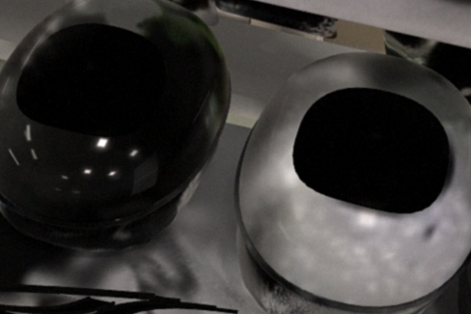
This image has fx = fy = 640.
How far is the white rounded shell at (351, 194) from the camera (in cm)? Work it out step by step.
Actual size ~ 30.3 cm
Endpoints: (250, 133), (467, 264)
Size in the image = sqrt((467 - 250)**2 + (264 - 133)**2) = 253 px
Distance = focal length * actual size / size in the image = 640 * 30.3 / 253 = 76.6 cm
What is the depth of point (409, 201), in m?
0.681
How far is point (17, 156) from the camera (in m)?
0.746
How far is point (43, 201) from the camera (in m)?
0.746
